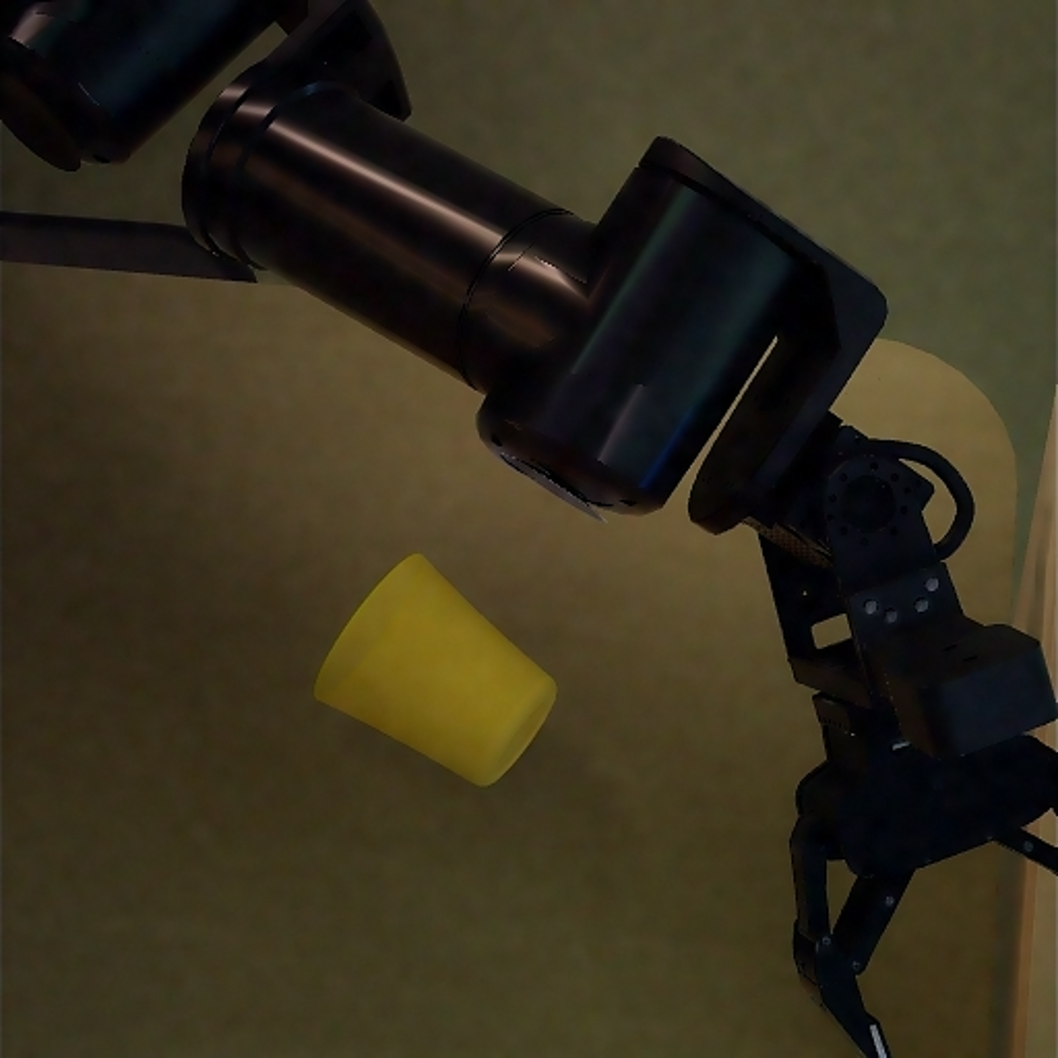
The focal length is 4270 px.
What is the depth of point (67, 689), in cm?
186.3
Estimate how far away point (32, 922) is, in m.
1.805
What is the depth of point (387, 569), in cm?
189.2
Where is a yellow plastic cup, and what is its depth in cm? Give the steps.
Pixel: (430, 680)
Endpoints: (396, 739), (485, 619)
Size in the image = √((485 - 396)² + (739 - 619)²) = 149 px
Physical size ≈ 6.3 cm
Depth = focal length · physical size / size in the image = 4270 · 6.3 / 149 = 180.5 cm
